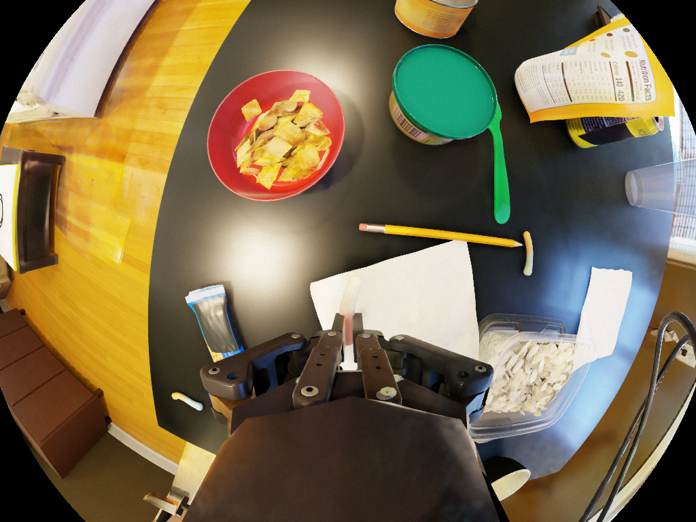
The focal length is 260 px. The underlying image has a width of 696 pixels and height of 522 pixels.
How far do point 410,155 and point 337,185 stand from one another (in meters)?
0.077

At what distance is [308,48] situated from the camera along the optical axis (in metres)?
0.208

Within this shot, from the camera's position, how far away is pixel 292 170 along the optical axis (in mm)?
219

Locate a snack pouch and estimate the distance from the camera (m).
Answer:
(565, 72), 0.131 m

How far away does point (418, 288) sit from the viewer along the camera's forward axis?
0.251 meters

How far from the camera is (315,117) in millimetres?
195

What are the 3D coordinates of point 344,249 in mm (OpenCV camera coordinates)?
(-3, -11, 245)

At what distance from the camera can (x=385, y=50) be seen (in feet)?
0.687

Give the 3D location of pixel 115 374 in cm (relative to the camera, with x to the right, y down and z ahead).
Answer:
(-160.0, 78.2, 110.3)

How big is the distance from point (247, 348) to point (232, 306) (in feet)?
0.170

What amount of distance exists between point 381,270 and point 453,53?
213 millimetres

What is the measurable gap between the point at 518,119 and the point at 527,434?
50.3cm

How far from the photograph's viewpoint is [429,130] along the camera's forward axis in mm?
161

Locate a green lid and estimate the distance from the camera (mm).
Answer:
[435, 100], 160 mm

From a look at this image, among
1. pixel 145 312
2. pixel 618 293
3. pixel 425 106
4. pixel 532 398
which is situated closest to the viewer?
pixel 425 106

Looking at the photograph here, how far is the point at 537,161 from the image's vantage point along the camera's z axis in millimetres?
230

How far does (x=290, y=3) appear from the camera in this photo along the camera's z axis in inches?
7.60

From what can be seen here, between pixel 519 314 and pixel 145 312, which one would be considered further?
pixel 145 312

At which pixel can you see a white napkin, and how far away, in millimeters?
(594, 316), 265 millimeters

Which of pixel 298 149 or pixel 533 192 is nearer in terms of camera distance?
pixel 298 149
